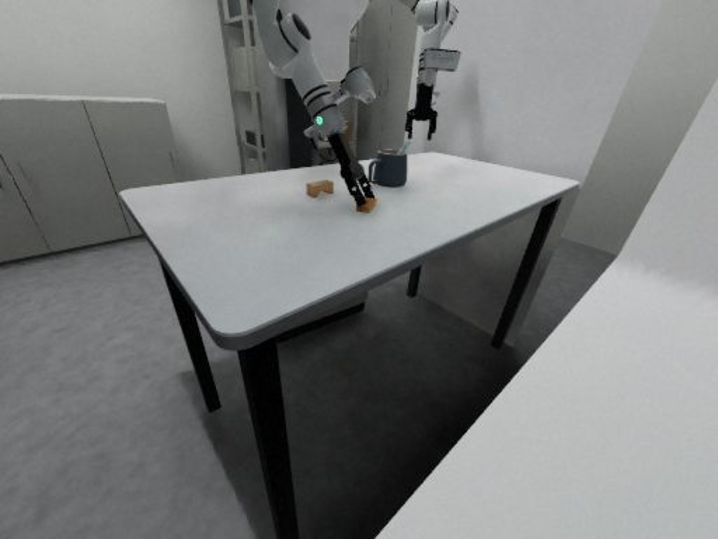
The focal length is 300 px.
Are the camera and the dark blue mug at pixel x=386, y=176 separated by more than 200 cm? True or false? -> false
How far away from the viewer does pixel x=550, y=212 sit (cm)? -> 102.7 cm
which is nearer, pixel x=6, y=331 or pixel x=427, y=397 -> pixel x=427, y=397
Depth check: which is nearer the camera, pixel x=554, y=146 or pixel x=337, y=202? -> pixel x=337, y=202
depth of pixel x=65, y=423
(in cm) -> 96.3 cm
